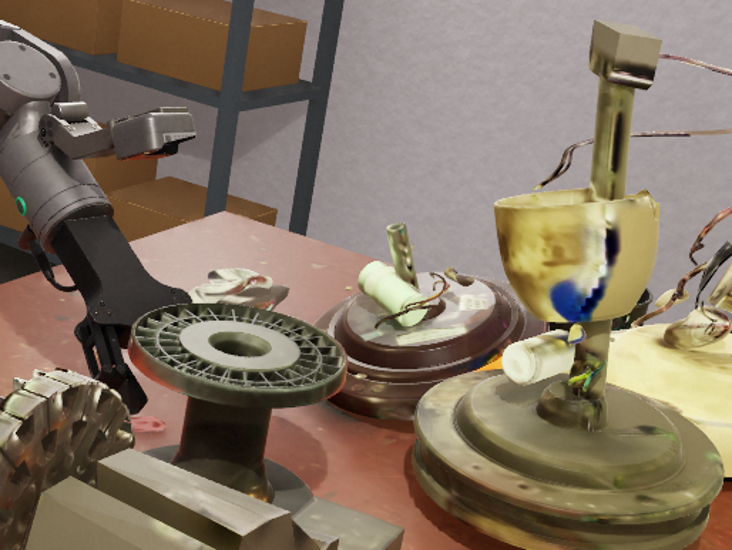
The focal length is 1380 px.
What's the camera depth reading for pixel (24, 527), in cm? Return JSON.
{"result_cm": 59.0}
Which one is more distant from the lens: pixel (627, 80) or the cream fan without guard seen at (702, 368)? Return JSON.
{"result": "cream fan without guard seen at (702, 368)"}
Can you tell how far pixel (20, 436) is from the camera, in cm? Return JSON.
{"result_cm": 57.9}
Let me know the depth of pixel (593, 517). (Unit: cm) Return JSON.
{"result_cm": 87.2}
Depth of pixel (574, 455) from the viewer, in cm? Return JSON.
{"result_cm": 91.0}
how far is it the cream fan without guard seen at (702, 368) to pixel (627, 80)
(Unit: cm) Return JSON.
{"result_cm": 31.5}
